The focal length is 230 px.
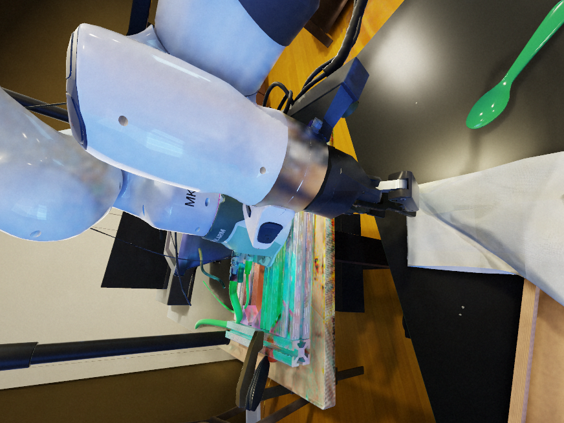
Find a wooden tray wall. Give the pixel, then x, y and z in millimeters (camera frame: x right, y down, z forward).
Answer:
[528,316], at (224, 95, 201)

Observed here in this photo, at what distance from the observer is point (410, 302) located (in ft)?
1.021

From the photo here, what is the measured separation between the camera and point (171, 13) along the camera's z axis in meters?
0.164

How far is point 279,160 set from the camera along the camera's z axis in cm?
17.5

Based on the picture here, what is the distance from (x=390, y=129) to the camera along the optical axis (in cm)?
40.4

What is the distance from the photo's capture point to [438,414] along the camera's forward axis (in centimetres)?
25.8

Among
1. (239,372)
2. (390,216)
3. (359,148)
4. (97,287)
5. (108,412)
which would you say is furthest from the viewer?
(239,372)

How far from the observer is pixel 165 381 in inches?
59.42

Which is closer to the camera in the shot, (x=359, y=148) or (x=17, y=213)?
(x=17, y=213)

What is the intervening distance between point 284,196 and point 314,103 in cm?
10.5

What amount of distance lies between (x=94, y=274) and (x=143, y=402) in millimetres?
838

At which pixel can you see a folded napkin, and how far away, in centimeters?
(462, 223), 26.5 centimeters

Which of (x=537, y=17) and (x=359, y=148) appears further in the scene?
(x=359, y=148)

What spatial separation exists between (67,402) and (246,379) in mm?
1523

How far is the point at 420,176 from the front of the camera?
340 millimetres

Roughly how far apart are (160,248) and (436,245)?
104.3 centimetres

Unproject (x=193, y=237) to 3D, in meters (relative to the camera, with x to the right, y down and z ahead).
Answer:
(-0.228, 0.068, 0.621)

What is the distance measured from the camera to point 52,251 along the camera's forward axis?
1.495 meters

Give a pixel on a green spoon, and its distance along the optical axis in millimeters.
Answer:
[498, 99], 275 millimeters

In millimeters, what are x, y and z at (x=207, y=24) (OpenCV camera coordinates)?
(-48, -124, 157)
